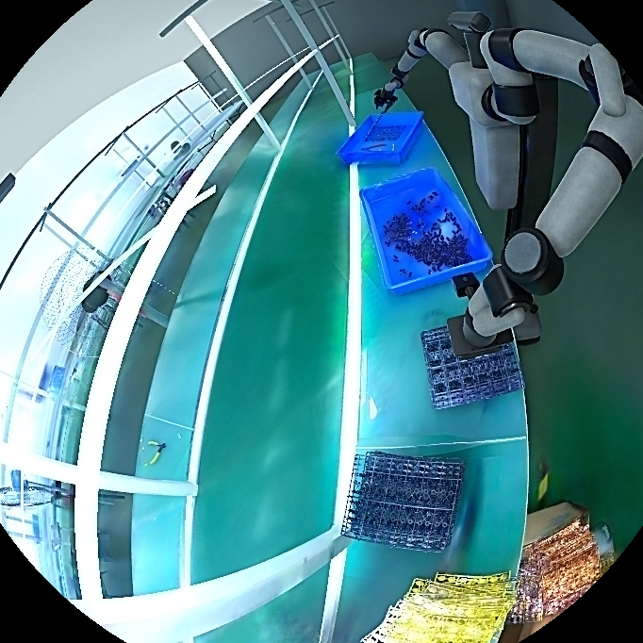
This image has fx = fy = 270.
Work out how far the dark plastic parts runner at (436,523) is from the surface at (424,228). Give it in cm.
75.8

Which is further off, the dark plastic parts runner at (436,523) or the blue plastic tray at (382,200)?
blue plastic tray

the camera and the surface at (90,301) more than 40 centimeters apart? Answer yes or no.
Yes

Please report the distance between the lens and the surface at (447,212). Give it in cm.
72.6

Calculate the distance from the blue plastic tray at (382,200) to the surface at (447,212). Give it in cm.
25.1

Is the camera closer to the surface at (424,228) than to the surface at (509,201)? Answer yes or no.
No

